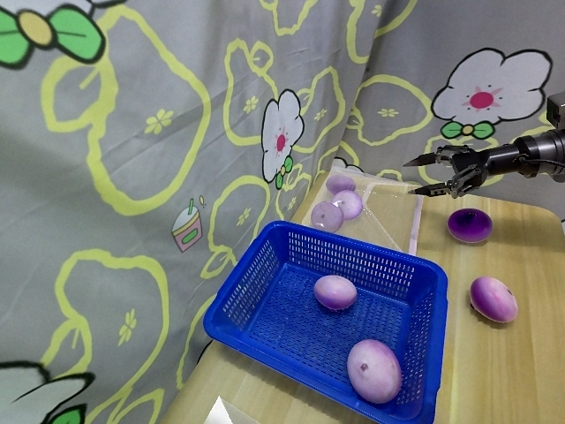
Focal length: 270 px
<question>Depth estimate for the purple onion at 492,300, please.</question>
<answer>Approximately 45.9 centimeters.</answer>
<question>Which one's nearer, the blue plastic basket at 278,231 or the point at 387,377?</question>
<answer>The point at 387,377 is in front.</answer>
<question>Which of the two, the point at 283,36 or the point at 150,417, is further from the camera?</question>
<answer>The more distant is the point at 283,36.</answer>
